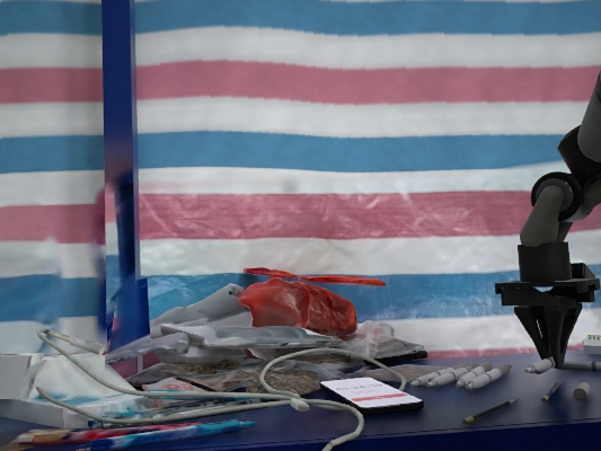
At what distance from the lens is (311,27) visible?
97.1 centimetres

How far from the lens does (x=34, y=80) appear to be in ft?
3.030

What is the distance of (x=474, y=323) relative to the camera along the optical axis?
37.90 inches

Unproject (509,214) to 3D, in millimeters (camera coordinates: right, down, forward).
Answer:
(347, -18, 995)

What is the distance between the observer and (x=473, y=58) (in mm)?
996

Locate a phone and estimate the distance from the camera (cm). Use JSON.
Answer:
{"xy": [356, 394], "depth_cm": 63.1}

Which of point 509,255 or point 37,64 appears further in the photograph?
point 509,255

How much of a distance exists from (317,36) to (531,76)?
1.203ft

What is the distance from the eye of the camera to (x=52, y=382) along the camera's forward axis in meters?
0.635

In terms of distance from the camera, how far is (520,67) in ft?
3.297

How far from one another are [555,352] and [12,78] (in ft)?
2.858

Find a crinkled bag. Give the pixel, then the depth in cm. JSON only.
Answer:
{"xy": [174, 350], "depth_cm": 74.5}

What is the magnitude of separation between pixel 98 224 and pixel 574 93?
813 mm

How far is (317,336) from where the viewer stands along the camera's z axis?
793 mm

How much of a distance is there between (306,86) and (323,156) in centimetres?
11.8

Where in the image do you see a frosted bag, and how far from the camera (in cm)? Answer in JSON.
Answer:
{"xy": [255, 334], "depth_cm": 74.4}

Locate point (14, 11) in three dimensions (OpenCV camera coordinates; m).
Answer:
(-0.457, -0.341, 0.928)

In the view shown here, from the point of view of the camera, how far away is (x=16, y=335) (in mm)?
861

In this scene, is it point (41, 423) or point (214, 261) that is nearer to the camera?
point (41, 423)

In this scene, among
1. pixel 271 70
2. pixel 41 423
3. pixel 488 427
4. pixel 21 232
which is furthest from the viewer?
pixel 271 70

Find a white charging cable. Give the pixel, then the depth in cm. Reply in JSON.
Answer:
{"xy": [294, 399], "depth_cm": 53.9}

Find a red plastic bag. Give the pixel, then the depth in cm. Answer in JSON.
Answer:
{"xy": [295, 301], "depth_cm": 83.1}
